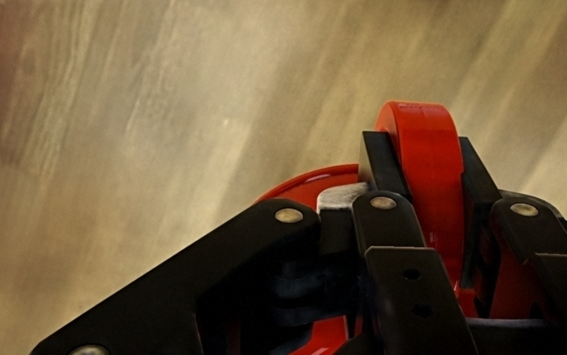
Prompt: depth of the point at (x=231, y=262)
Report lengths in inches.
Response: Around 4.2 in

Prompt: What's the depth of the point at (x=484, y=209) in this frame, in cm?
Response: Around 13.5 cm

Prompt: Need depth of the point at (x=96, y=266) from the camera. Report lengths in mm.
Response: Around 345 mm

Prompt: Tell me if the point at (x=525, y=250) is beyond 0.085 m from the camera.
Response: Yes

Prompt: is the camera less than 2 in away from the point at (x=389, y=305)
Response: No

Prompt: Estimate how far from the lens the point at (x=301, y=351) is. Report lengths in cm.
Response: Around 16.6 cm

